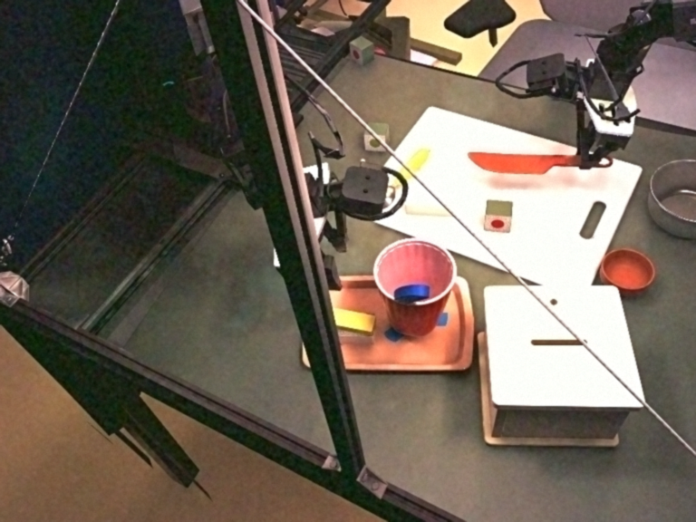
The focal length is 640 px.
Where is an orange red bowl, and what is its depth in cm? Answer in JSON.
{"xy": [632, 267], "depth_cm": 86.6}
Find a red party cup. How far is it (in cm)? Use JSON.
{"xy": [413, 316], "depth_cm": 77.2}
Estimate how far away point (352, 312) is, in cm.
83.4
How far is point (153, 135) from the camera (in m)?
1.117
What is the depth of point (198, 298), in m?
0.919
